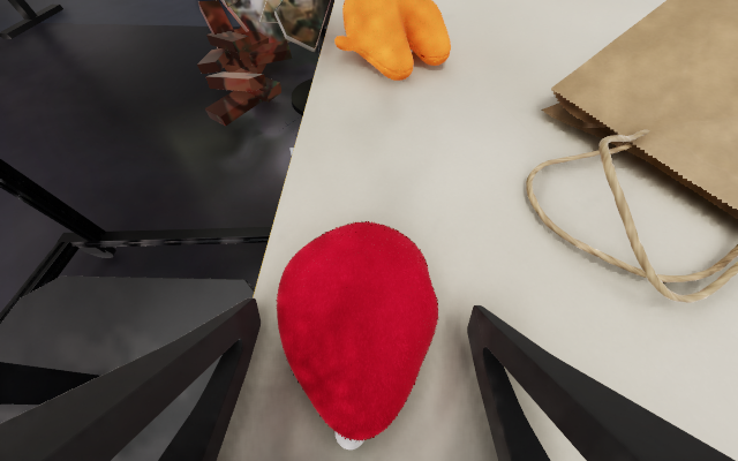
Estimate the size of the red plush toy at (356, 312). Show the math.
Real span: about 6.5 cm
Edges: (310, 240), (410, 394)
Span in the image = sqrt((410 - 310)^2 + (394 - 240)^2) = 184 px
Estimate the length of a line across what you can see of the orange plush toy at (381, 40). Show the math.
Real span: about 9.8 cm
Edges: (334, 40), (449, 40)
Span in the image = 449 - 334 = 115 px
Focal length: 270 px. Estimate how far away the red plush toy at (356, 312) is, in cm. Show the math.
Distance from the camera = focal length * real span / span in the image = 270 * 6.5 / 184 = 9.5 cm
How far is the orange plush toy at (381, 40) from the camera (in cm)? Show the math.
Distance from the camera = focal length * real span / span in the image = 270 * 9.8 / 115 = 23.0 cm
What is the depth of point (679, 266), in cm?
13.8
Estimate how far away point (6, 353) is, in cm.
59.8
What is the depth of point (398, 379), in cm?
8.7
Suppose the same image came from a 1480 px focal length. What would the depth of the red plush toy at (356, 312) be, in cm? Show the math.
Distance from the camera = focal length * real span / span in the image = 1480 * 6.5 / 184 = 52.3 cm
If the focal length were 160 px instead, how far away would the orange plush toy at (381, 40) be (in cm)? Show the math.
Distance from the camera = focal length * real span / span in the image = 160 * 9.8 / 115 = 13.6 cm
